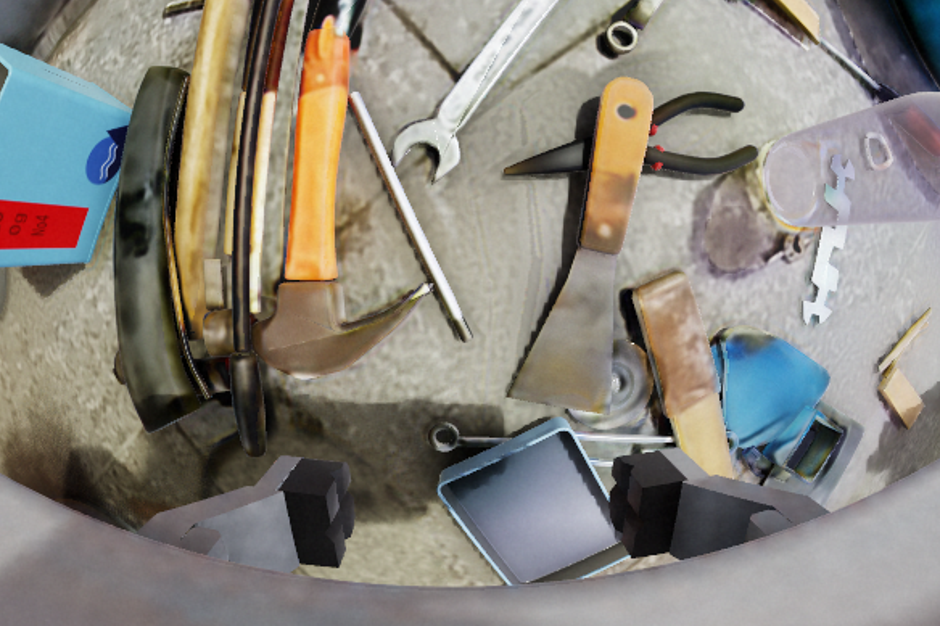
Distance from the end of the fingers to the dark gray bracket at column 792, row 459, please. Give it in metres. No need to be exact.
0.30 m

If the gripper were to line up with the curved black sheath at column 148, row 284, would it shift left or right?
left

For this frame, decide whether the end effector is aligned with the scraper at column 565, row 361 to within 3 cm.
no

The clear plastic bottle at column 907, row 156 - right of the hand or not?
yes

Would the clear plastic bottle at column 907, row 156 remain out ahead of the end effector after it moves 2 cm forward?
yes

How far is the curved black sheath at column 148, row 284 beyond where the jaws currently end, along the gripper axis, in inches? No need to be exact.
5 in

